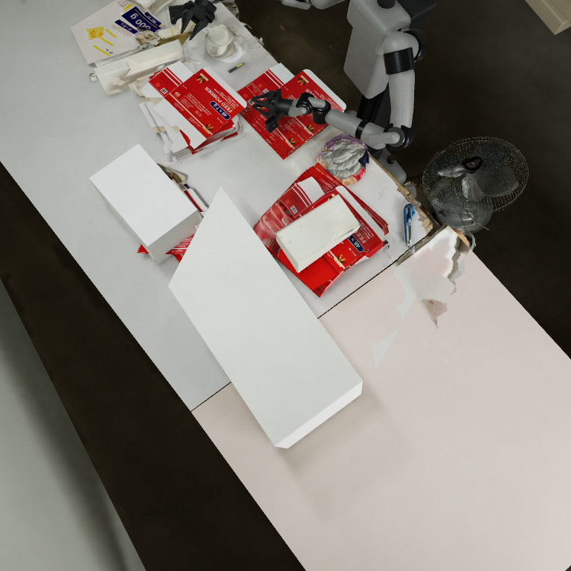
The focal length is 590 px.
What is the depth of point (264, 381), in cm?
162.6
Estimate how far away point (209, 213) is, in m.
1.758
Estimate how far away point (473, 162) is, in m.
2.604
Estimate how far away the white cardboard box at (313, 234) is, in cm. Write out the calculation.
Actual span: about 25.2 cm
Endpoints: (284, 254), (350, 210)
Apparent span = sqrt((350 - 284)^2 + (254 - 210)^2) = 79 px
Depth = focal length * actual span / apparent span = 590 * 25.2 / 79 = 188.2 cm
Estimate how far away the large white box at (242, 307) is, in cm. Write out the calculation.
Actual span: about 65.1 cm
Endpoints: (192, 239), (324, 421)
Apparent span = sqrt((324 - 192)^2 + (421 - 239)^2) = 225 px
Depth = focal length * actual span / apparent span = 590 * 65.1 / 225 = 170.7 cm
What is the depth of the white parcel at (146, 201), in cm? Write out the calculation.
Actual span: about 34.9 cm
Endpoints: (112, 161), (182, 242)
Apparent span = sqrt((182 - 112)^2 + (242 - 161)^2) = 107 px
Depth = focal length * actual span / apparent span = 590 * 34.9 / 107 = 192.4 cm
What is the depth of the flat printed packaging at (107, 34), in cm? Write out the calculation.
Actual span: about 31.2 cm
Endpoints: (80, 48), (150, 13)
Apparent span = sqrt((150 - 80)^2 + (48 - 13)^2) = 78 px
Depth = focal length * actual span / apparent span = 590 * 31.2 / 78 = 236.0 cm
